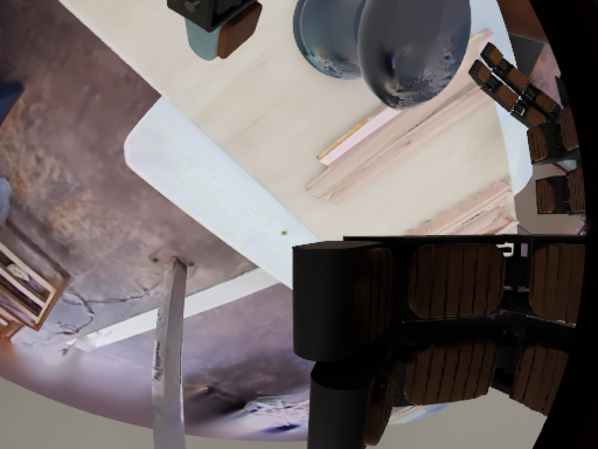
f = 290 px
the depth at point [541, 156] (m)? 0.113 m
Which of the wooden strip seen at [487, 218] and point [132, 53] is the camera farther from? the wooden strip seen at [487, 218]
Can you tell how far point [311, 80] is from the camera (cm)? 28.0 cm
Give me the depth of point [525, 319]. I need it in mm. 66 mm
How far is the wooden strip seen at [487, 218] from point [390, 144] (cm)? 24.6 cm
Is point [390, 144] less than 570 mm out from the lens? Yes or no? yes
